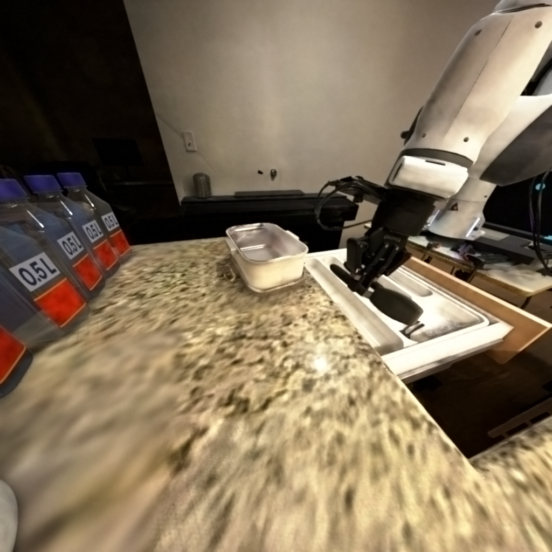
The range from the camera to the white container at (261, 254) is 41.4 cm.
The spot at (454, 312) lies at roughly 40.5 cm from the camera.
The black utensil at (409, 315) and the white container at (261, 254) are 29.9 cm apart.
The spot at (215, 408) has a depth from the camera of 17.0 cm.
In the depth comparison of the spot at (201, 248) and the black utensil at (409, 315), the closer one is the black utensil at (409, 315).
